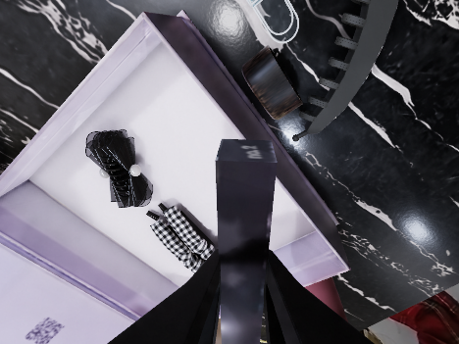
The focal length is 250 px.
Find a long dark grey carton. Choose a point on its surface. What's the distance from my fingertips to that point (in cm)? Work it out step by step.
Where the fingertips would meet: at (243, 260), depth ≈ 11.3 cm
Long dark grey carton: at (234, 188), depth ≈ 8.4 cm
Forward = object depth − fingertip depth = 8.4 − 11.3 = -2.9 cm
Right of the fingertips ≈ -0.1 cm
Down from the fingertips ≈ -3.4 cm
Distance = √(forward² + right² + down²) = √((-2.9)² + (-0.1)² + (-3.4)²) = 4.5 cm
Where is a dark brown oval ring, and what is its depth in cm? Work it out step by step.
Position in the image: (272, 85)
Edges: (253, 57), (290, 112)
Apparent size = √((290 − 253)² + (112 − 57)²) = 66 px
Actual size ≈ 4.2 cm
Depth = focal length × actual size / apparent size = 250 × 4.2 / 66 = 15.9 cm
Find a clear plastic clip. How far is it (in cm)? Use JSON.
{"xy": [275, 9], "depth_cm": 15.8}
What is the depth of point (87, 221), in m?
0.270
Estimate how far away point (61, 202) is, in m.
0.257
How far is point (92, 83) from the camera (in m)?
0.143
